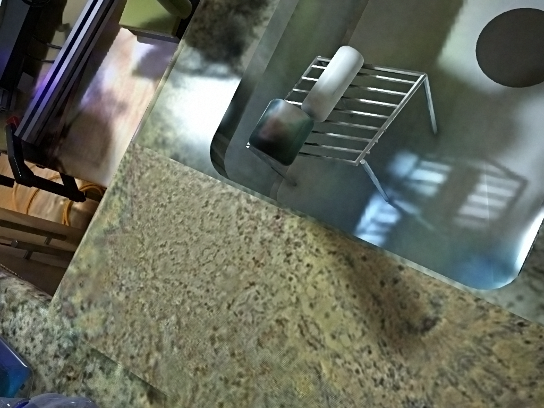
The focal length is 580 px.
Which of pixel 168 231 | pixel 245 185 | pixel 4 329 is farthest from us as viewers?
pixel 245 185

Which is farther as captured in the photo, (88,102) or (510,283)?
(88,102)

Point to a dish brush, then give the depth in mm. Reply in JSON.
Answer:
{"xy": [293, 130], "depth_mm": 569}

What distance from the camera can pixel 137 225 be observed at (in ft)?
2.022

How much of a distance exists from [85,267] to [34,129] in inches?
9.59

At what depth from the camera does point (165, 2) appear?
69.6 cm

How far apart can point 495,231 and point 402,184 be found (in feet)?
0.421

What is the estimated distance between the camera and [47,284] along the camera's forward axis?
784 mm

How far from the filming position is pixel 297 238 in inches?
21.86

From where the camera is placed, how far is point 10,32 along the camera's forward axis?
0.785 metres

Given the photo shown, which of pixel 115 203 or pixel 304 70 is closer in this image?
pixel 115 203

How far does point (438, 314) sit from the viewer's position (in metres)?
0.500

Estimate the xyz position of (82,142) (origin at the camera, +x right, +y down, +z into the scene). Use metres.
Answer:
(-0.254, -0.082, 0.775)

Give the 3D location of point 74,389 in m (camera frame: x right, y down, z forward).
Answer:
(-0.205, 0.192, 0.600)

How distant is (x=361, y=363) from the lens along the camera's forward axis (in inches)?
20.15

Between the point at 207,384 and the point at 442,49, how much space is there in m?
0.526

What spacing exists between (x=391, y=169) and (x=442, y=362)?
32.6 cm

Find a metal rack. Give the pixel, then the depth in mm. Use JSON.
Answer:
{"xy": [412, 90], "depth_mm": 584}

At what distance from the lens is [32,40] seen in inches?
32.56
